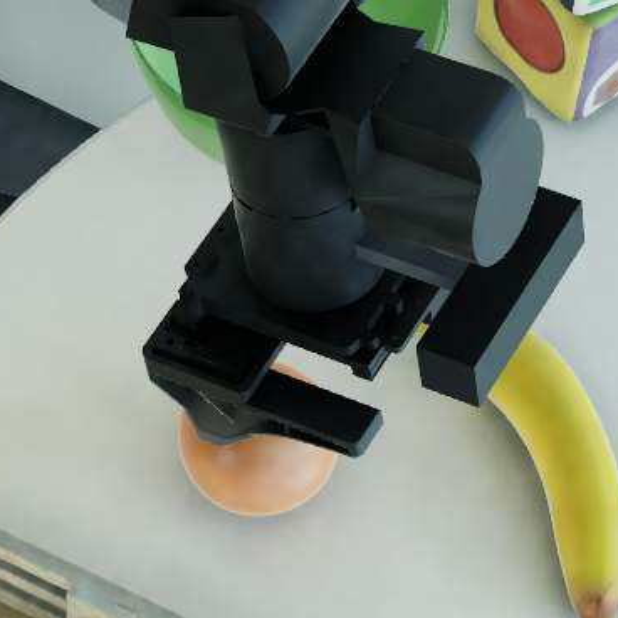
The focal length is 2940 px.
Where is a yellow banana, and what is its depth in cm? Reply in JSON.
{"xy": [597, 484], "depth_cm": 131.8}
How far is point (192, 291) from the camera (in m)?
1.18
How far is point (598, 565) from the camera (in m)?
1.31
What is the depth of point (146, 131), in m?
1.44
